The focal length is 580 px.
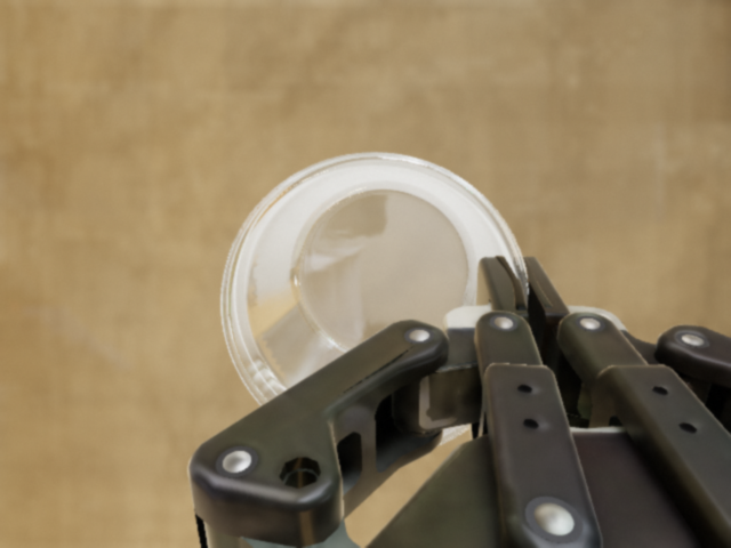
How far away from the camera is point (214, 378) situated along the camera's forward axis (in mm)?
242

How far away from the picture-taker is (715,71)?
0.204 m

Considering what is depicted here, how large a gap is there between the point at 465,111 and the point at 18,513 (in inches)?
10.31

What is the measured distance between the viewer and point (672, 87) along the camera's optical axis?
0.206m

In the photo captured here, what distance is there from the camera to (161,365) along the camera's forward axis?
0.799 feet

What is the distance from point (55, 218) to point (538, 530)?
0.231 metres

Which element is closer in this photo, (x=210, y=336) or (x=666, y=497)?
(x=666, y=497)

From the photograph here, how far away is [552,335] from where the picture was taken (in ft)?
0.431

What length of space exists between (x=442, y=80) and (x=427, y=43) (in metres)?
0.014

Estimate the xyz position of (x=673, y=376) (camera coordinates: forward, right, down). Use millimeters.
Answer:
(98, 52, 17)

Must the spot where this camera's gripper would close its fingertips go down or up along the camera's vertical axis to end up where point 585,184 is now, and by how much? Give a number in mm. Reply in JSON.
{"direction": "up", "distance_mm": 37}

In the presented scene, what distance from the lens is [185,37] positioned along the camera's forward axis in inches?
8.67

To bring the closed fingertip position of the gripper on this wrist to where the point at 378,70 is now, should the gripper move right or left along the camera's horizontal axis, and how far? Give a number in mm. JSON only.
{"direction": "left", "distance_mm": 36}

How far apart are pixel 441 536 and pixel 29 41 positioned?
0.242 meters

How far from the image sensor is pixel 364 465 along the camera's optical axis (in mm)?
109

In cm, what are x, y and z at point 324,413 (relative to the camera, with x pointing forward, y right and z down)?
(9.5, -0.7, 2.3)

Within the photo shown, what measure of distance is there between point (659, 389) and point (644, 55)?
15.5 cm

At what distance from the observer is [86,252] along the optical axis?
9.40 inches

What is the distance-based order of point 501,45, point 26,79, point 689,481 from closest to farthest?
point 689,481
point 501,45
point 26,79

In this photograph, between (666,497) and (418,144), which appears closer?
(666,497)

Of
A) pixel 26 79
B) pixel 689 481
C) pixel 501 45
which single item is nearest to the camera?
pixel 689 481

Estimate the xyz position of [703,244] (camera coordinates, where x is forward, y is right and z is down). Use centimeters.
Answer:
(21.3, 12.4, -1.1)

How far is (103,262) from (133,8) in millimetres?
100

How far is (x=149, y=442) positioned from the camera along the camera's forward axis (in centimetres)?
25.0

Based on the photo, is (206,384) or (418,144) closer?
(418,144)

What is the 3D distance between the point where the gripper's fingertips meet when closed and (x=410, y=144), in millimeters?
76

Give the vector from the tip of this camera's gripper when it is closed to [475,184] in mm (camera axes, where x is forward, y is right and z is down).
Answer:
(49, 1, -38)
